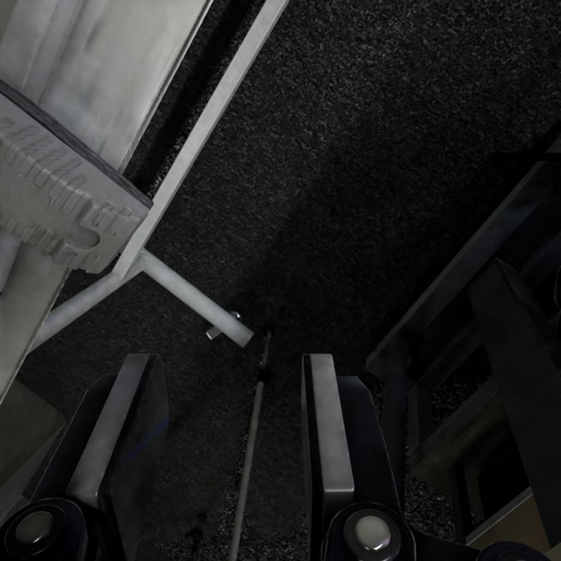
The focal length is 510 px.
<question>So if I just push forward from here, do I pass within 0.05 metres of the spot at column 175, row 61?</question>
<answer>nope</answer>
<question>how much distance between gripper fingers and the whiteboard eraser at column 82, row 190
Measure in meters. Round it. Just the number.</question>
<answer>0.23</answer>
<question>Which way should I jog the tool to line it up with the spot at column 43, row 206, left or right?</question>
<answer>left</answer>
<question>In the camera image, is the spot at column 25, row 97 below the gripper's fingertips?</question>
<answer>nope</answer>
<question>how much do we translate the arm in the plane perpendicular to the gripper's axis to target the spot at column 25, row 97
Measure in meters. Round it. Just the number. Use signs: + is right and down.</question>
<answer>(-0.15, -0.02)</answer>
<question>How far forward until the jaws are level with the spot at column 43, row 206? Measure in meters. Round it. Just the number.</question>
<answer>0.20</answer>
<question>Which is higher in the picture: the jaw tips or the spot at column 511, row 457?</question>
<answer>the jaw tips</answer>
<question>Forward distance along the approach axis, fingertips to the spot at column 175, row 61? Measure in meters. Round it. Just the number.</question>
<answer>0.26</answer>
